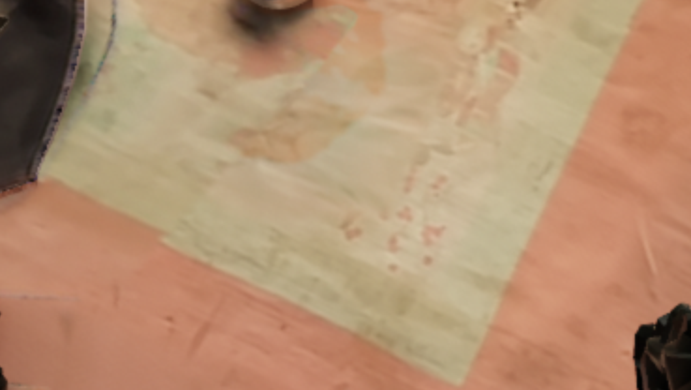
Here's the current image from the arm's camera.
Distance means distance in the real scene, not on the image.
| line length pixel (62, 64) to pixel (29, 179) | 0.04 meters |
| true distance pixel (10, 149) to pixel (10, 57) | 0.03 meters |
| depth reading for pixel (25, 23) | 0.38 meters |
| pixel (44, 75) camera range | 0.38 meters |
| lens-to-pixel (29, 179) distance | 0.38 meters |
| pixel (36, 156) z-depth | 0.38 meters |
